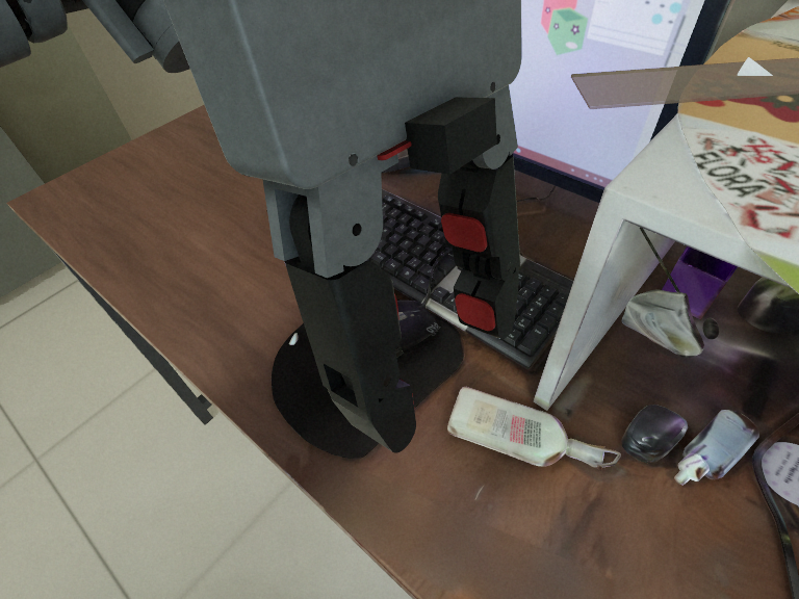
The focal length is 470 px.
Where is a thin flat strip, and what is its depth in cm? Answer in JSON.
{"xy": [722, 76], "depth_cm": 34.1}
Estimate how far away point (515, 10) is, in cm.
25.2
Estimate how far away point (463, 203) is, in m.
0.30
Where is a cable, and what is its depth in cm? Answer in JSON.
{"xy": [792, 570], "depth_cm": 36.2}
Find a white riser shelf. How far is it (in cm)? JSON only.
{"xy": [633, 203], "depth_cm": 26.7}
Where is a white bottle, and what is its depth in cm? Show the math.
Pixel: (485, 419)
Edges: (453, 407), (566, 448)
Apparent size = sqrt((566 - 453)^2 + (448 - 407)^2) = 120 px
Real size: about 10.7 cm
Distance from the camera = focal length * real size / apparent size = 470 * 10.7 / 120 = 41.9 cm
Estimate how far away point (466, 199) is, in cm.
30.3
